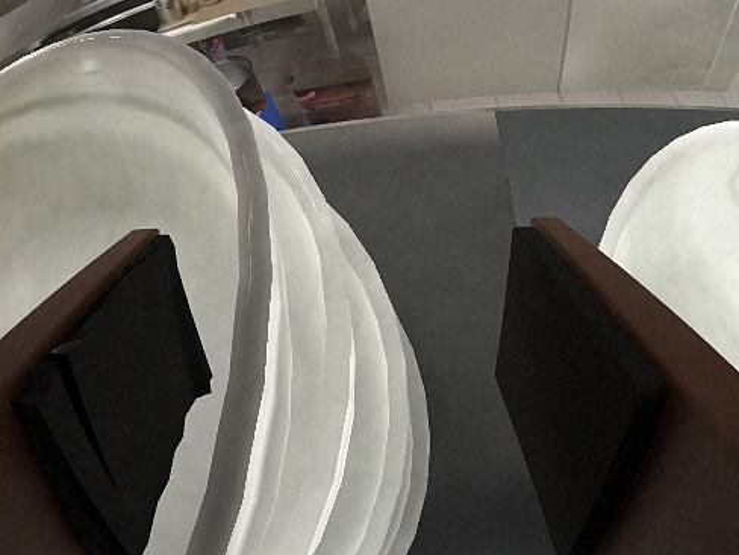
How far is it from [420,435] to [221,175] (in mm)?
94

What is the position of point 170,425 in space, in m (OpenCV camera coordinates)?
(-0.027, 0.020, 0.058)

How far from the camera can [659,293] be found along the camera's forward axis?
0.559 ft

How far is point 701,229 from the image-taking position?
0.170 m

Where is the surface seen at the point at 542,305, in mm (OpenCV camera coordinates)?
(19, 3, 51)

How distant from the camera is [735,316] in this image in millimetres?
159

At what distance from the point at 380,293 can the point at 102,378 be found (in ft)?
0.300

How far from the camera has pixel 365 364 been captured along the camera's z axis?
0.546 feet

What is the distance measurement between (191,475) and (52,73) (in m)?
0.131

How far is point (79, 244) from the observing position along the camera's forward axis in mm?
147

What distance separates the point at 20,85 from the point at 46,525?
15.5 centimetres

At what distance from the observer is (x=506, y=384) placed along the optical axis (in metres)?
0.066

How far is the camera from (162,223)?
14.3 cm

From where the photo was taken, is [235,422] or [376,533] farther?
[376,533]

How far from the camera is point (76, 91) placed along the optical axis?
12.7 cm

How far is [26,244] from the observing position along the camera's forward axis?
6.07 inches

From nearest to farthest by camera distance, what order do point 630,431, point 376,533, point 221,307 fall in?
point 630,431
point 376,533
point 221,307

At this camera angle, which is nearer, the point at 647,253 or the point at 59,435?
the point at 59,435

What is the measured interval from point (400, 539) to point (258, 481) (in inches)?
3.36

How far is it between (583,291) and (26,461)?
0.177 feet

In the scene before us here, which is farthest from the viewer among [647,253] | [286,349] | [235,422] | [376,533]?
[647,253]

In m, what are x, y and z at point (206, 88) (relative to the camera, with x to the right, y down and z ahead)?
(-0.033, -0.038, 0.086)
